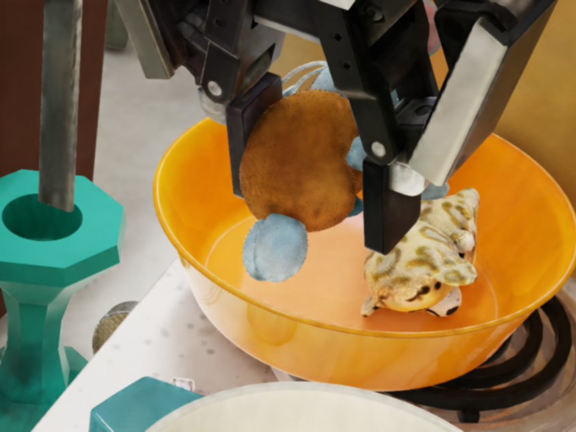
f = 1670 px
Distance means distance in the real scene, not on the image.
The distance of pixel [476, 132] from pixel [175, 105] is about 56.9 in.
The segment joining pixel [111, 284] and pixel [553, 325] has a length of 38.5 in.
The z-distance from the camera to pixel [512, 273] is 25.8 in.
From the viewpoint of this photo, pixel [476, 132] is 17.8 in away.
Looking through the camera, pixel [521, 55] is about 17.3 in away.
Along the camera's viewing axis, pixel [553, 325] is 25.8 in out.
